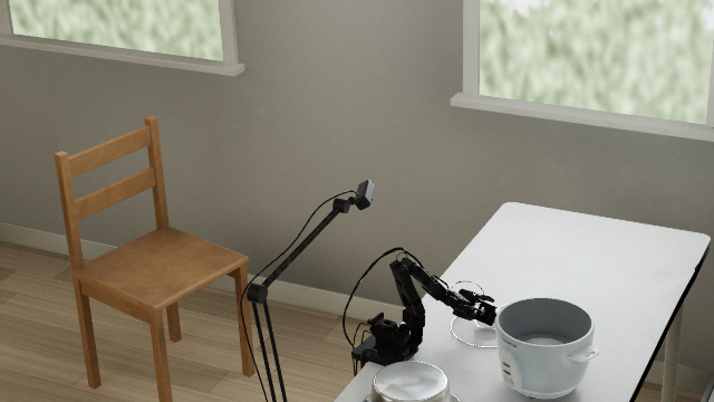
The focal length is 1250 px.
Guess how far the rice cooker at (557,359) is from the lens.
~2.70 m
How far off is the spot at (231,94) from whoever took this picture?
~4.44 m
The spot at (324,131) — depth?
~4.32 m
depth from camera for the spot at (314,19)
~4.16 m
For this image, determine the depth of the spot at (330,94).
~4.25 m
